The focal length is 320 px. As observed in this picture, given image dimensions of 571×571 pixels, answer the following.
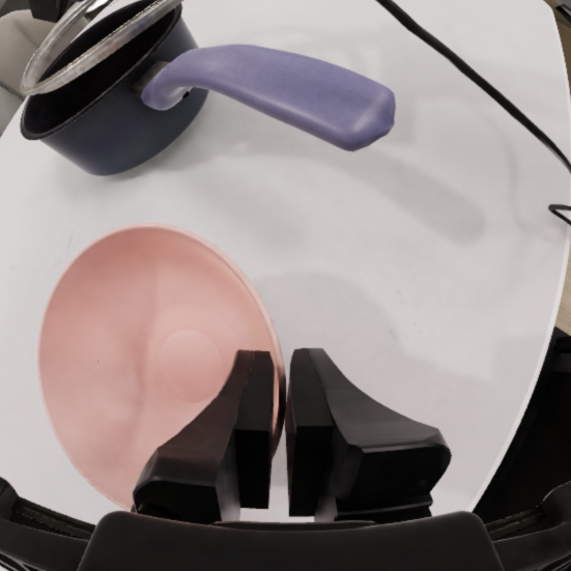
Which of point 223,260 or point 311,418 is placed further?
point 223,260

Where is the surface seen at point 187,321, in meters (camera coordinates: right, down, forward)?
(-0.055, 0.020, 0.170)

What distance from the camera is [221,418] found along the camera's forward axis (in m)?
0.068

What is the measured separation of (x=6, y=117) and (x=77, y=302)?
2.679 feet

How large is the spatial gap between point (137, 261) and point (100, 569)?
150 millimetres

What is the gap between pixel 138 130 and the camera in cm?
19.5

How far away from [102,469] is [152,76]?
0.754 feet

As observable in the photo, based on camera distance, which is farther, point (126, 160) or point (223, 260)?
point (126, 160)

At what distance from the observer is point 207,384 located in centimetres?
16.4

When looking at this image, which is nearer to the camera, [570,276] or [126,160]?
[126,160]

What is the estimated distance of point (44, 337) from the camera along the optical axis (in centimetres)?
12.8

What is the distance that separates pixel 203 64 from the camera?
0.361 ft

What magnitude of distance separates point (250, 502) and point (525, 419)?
30.27 inches

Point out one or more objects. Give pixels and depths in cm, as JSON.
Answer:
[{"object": "dark blue pot", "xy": [102, 109], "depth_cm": 16.2}]

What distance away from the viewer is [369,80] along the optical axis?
0.092 metres

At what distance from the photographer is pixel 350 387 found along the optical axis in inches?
3.38

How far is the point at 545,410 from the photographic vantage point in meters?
0.503

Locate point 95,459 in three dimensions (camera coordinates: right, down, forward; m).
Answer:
(-0.098, 0.089, 0.125)
